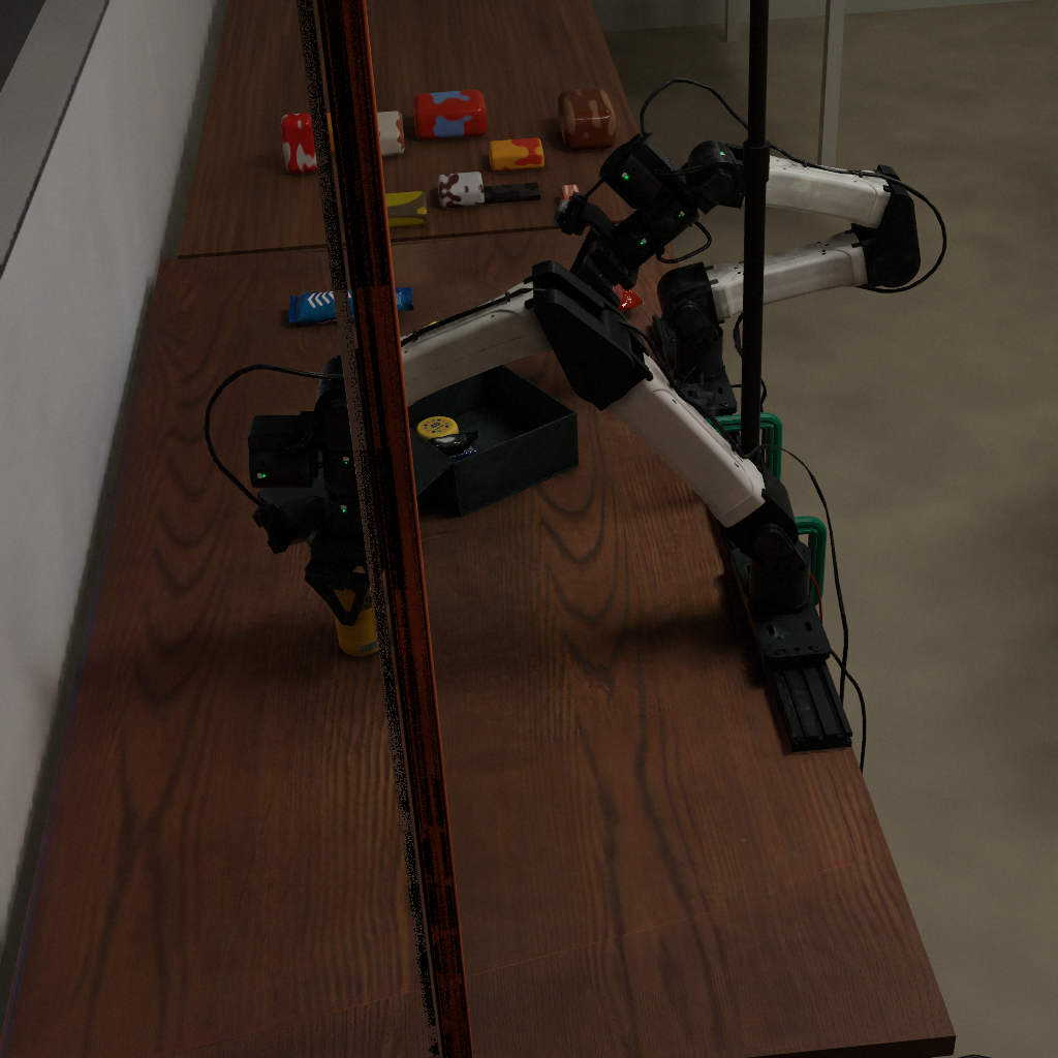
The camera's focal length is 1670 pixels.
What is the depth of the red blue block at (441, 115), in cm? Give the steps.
Actual size ≈ 12.6 cm
Endpoints: (414, 117), (485, 112)
Size in the image = sqrt((485 - 414)^2 + (117 - 112)^2) = 71 px
Distance = focal length * actual size / size in the image = 1670 * 12.6 / 71 = 296.4 cm
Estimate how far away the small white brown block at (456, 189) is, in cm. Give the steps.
Actual size ≈ 7.3 cm
Endpoints: (439, 191), (483, 188)
Size in the image = sqrt((483 - 439)^2 + (191 - 188)^2) = 44 px
Distance = focal length * actual size / size in the image = 1670 * 7.3 / 44 = 277.1 cm
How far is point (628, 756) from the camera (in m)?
1.655
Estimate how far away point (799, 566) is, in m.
1.730
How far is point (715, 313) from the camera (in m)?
2.118
